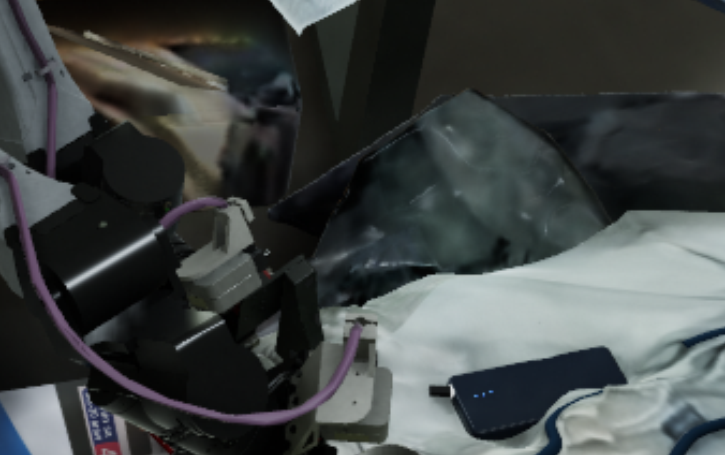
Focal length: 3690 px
which nearer point <241, 387> vs point <430, 445>: point <241, 387>
point <196, 340> z distance from camera: 2.15 m
distance camera to the dark navy power bank near <537, 389>: 2.98 m
estimated depth of point <267, 441>: 2.26 m
distance from point <509, 194> to the dark navy power bank near <537, 389>: 0.35 m
depth at point <346, 374>: 2.16 m
